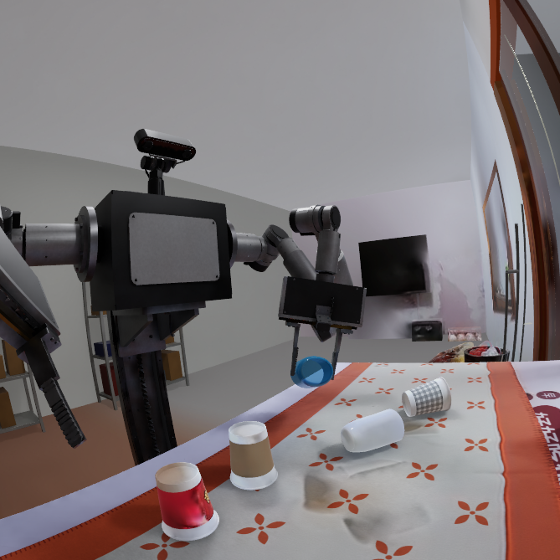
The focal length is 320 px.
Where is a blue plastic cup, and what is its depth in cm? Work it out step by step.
Position in the image: (320, 376)
Opposite edges: (295, 372), (332, 372)
Apparent span = 332 - 295 = 37 px
Real span ≈ 6.8 cm
Distance from the camera = focal length · real span / apparent span = 320 · 6.8 / 37 = 58.8 cm
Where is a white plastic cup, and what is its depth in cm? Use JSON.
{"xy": [367, 431], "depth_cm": 45.3}
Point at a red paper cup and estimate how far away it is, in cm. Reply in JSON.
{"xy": [182, 521], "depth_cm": 28.4}
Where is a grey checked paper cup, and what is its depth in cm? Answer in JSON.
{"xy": [425, 398], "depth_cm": 55.7}
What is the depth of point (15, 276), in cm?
18.3
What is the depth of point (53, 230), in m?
0.472
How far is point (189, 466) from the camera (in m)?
0.338
